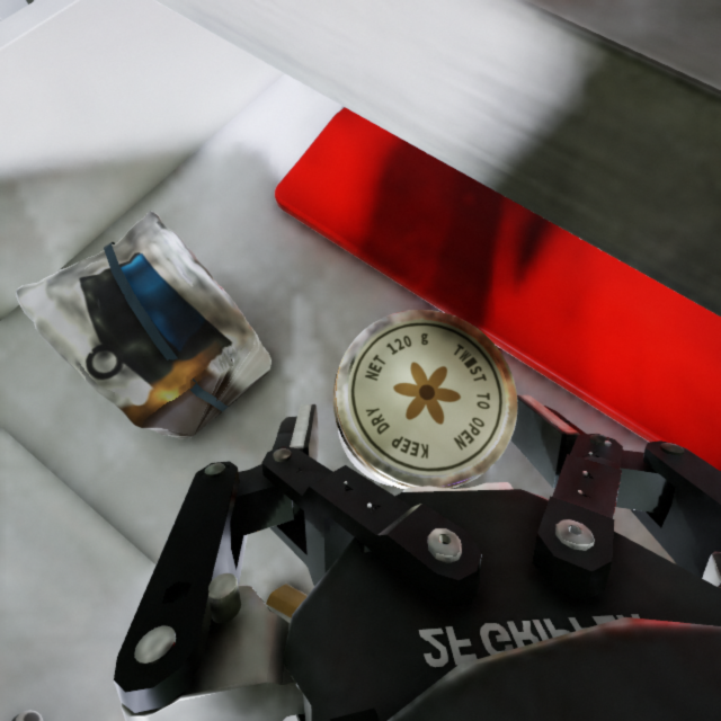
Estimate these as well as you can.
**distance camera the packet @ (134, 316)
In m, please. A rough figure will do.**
0.17

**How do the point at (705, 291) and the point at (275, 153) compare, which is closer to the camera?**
point at (705, 291)

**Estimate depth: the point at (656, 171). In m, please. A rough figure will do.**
0.07

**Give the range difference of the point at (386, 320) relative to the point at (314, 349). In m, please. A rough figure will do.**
-0.09

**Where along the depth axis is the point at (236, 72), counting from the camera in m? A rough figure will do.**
0.27

